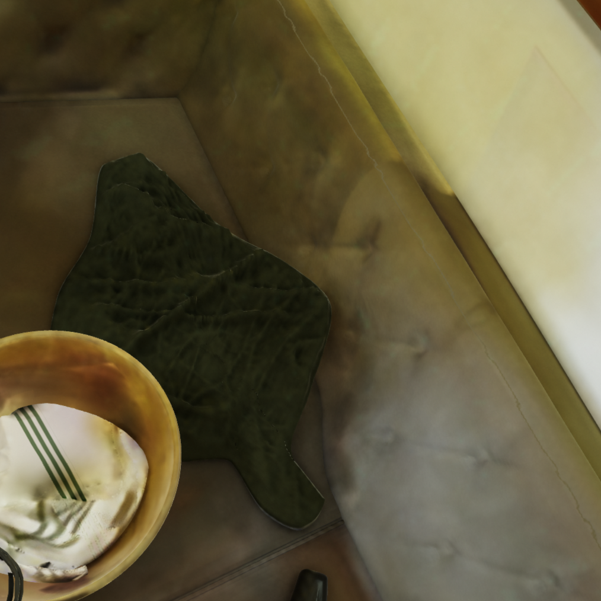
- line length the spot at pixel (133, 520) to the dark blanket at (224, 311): 33.0 cm
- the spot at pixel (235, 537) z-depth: 89.5 cm
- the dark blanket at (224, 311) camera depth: 99.2 cm
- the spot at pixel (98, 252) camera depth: 98.8 cm
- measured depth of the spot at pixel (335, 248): 102.1 cm
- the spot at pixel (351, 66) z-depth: 108.6 cm
